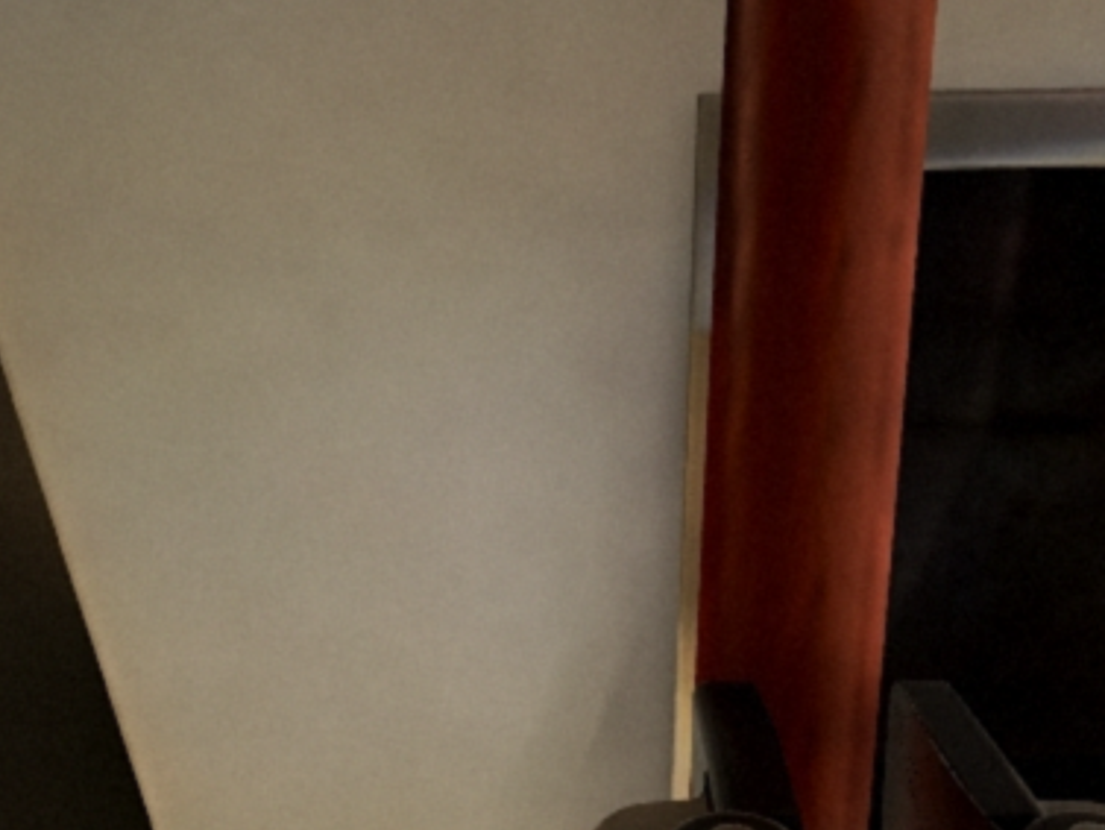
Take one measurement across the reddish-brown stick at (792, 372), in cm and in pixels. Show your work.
Actual size ≈ 2.1 cm
Edges: (709, 366), (905, 382)
Apparent size = sqrt((905 - 709)^2 + (382 - 366)^2) = 197 px
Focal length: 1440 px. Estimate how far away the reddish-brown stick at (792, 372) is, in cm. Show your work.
Distance = focal length * actual size / apparent size = 1440 * 2.1 / 197 = 15.4 cm
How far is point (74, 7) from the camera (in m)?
0.268
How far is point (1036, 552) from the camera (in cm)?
66.9
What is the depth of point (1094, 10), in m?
0.273
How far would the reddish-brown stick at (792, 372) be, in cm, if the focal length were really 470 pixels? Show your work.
Distance = focal length * actual size / apparent size = 470 * 2.1 / 197 = 5.0 cm
